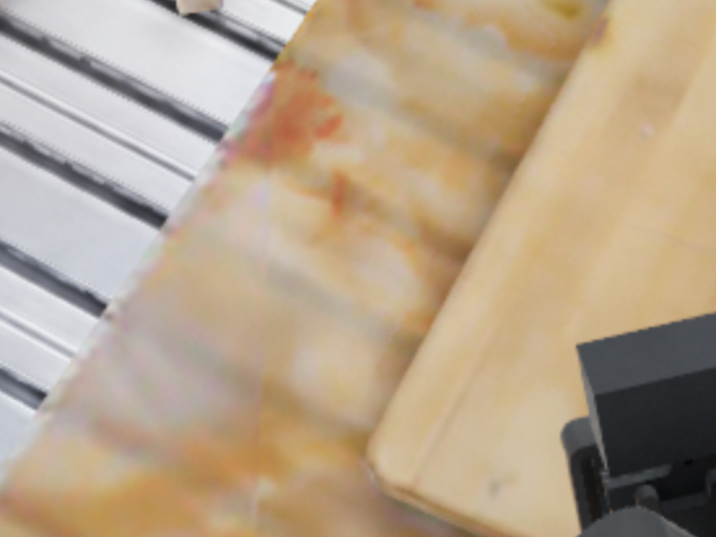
Query: In the actual world, the surface at (478, 491) is how far from the surface at (278, 468)?
Options: 3.5cm | 7.3cm
Result: 7.3cm
Query: is the surface at (252, 512) further away than 39cm from cam
Options: Yes | No
Result: Yes
Query: what is distance of the surface at (278, 468) to the camera
Options: 79.3cm | 39.3cm
Result: 79.3cm
Query: What's the z-distance of the surface at (478, 491) from the camera?
Options: 120.5cm | 76.4cm
Result: 76.4cm
Query: Verify: the surface at (434, 403) has smaller depth from the camera than the surface at (696, 489).
Options: Yes | No
Result: No
Query: What's the depth to the surface at (673, 304)?
Options: 122.5cm | 190.6cm | 78.7cm
Result: 78.7cm
Query: How far back from the lens is the surface at (335, 447)?
Options: 79.5cm | 36.8cm
Result: 79.5cm
